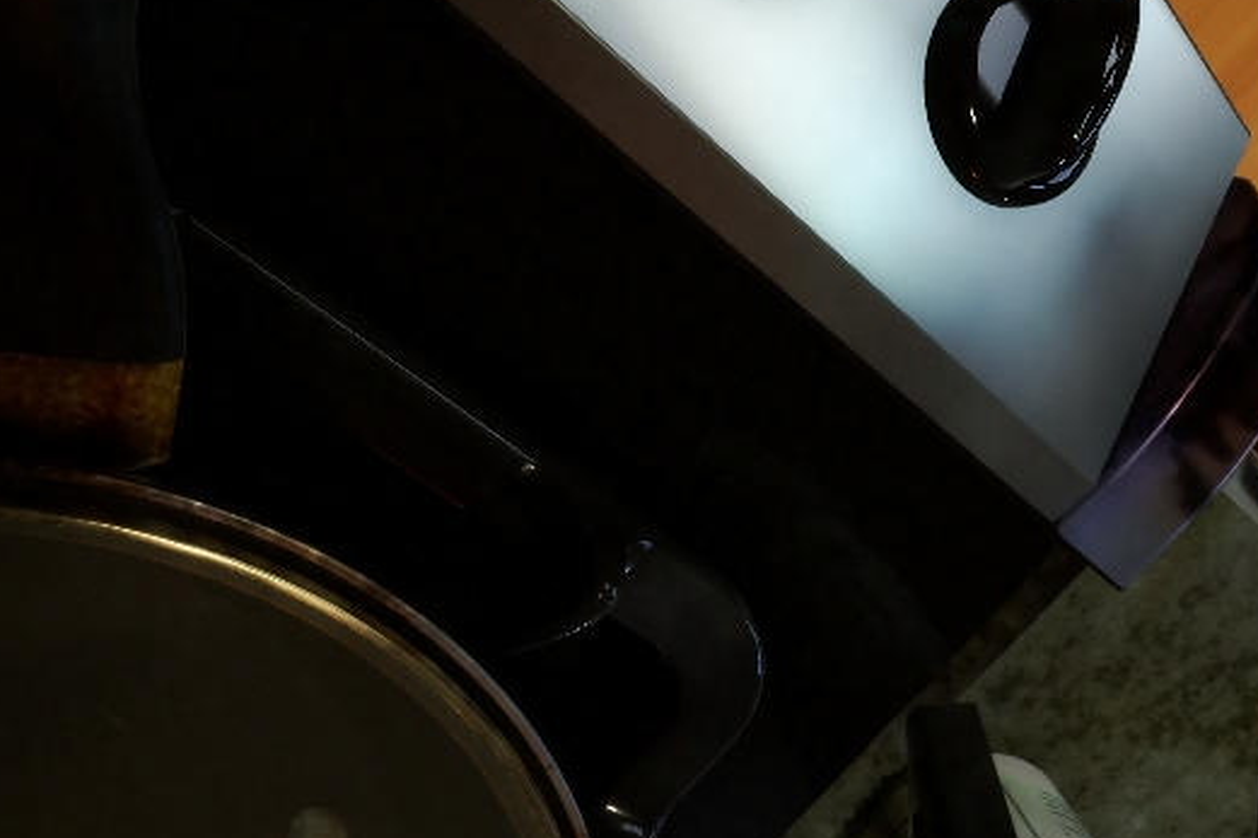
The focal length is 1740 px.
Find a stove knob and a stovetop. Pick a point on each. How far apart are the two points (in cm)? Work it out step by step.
Stove knob: at (1027, 76), depth ≈ 34.7 cm
Stovetop: at (585, 527), depth ≈ 31.7 cm
Gap in the image plane ≈ 12.5 cm
Depth gap = 34.7 - 31.7 = 3.0 cm
Distance = √(gap in the image plane² + depth gap²) = √(12.5² + 3.0²) = 12.9 cm
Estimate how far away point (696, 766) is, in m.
0.367
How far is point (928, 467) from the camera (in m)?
0.377
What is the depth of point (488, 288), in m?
0.330
